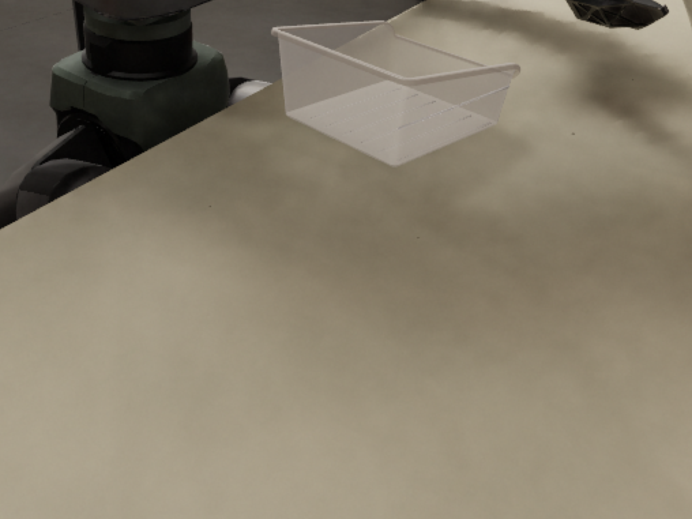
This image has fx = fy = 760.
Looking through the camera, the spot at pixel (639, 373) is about 27.0 cm away.
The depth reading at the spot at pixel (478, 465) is 23.0 cm.
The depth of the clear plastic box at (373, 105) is 37.7 cm.
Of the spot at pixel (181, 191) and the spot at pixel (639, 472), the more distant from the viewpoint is the spot at pixel (181, 191).
